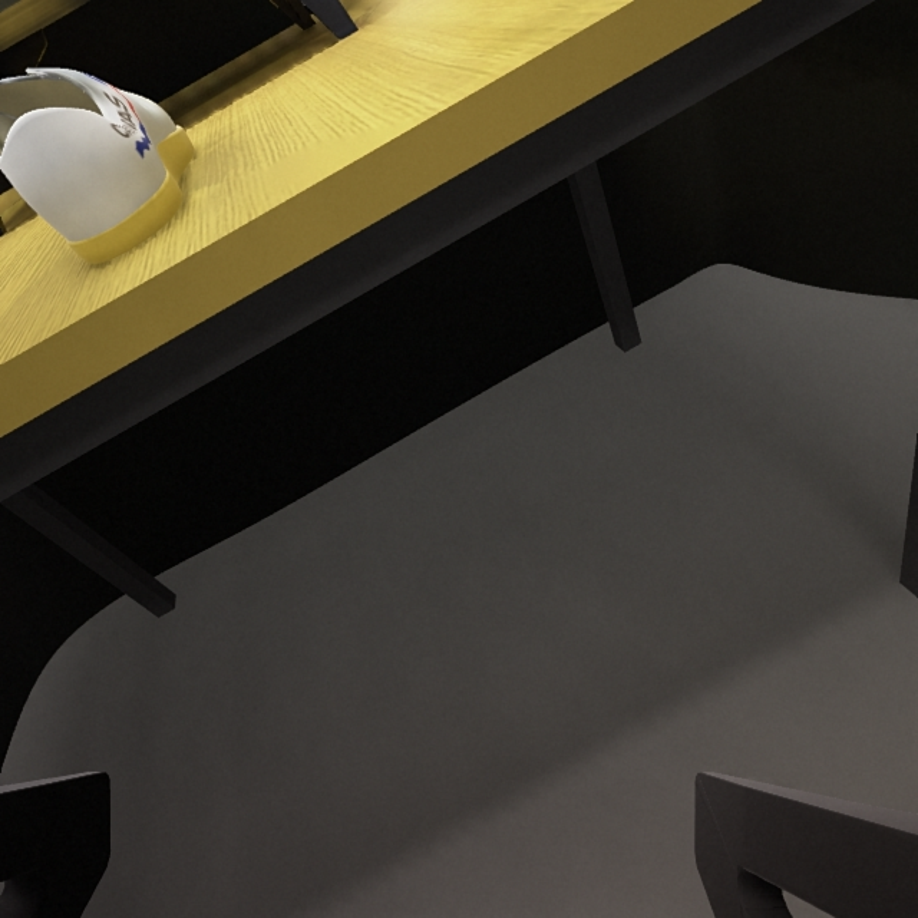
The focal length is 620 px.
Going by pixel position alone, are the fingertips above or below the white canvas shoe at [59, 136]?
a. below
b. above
a
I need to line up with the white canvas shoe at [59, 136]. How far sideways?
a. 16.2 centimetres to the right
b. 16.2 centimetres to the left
b
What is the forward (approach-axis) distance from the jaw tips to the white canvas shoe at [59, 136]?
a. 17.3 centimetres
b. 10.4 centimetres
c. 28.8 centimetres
a
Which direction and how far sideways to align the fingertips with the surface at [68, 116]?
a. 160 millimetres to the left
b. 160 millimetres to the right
a
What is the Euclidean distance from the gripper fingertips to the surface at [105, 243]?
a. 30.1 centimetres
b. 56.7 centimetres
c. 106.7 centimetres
a
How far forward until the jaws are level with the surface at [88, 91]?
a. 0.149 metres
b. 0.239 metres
b
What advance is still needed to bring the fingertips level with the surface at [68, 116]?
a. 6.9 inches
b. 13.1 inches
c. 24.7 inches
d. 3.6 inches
a
